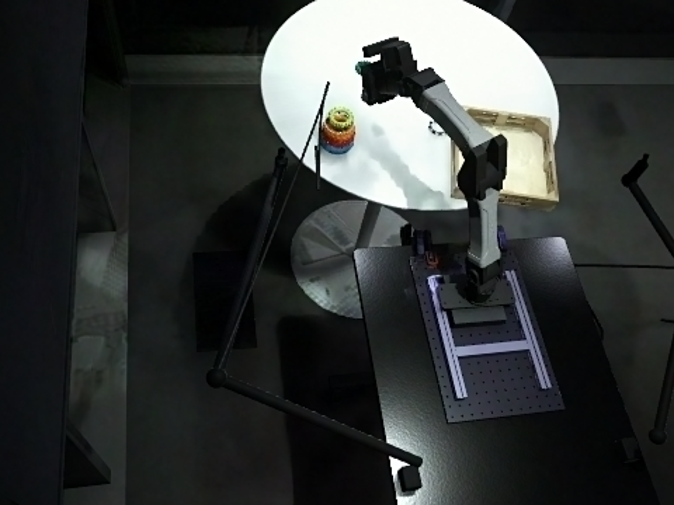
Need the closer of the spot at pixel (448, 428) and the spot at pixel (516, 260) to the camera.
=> The spot at pixel (448, 428)
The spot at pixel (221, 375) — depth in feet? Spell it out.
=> Four feet
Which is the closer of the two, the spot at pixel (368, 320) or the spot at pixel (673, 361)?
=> The spot at pixel (673, 361)
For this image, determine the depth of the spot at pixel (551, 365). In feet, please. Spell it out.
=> Five feet
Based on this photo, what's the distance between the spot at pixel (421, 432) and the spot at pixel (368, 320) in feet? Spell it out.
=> One foot
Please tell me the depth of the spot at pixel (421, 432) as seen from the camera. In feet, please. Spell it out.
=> Five feet
